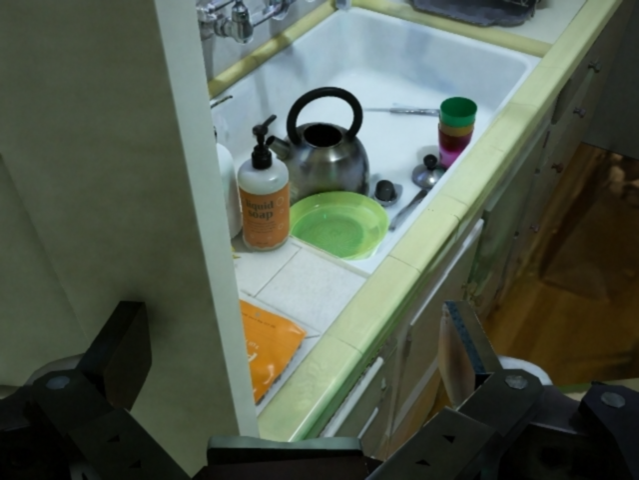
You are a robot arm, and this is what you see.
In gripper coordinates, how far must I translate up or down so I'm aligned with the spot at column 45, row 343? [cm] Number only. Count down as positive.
1.8
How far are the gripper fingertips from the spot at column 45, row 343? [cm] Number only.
8.8
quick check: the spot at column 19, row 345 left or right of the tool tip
left
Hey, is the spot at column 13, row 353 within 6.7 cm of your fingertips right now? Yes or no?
no
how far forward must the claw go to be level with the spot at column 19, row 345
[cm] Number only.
0.9
